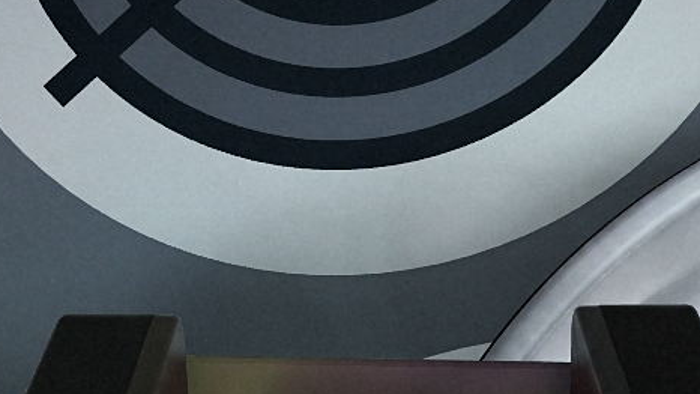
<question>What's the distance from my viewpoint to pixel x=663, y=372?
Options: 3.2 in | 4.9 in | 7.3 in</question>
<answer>3.2 in</answer>
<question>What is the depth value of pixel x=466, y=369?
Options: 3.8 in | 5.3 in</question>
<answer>3.8 in</answer>
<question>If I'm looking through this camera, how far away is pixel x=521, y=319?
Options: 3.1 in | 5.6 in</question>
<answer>5.6 in</answer>
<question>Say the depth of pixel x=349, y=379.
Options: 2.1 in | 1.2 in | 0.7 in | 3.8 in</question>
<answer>3.8 in</answer>
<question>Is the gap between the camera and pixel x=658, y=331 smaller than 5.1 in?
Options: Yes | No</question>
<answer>Yes</answer>
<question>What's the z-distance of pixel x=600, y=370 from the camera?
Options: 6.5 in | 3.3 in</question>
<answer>3.3 in</answer>
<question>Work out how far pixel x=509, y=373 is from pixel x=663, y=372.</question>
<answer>0.6 in</answer>
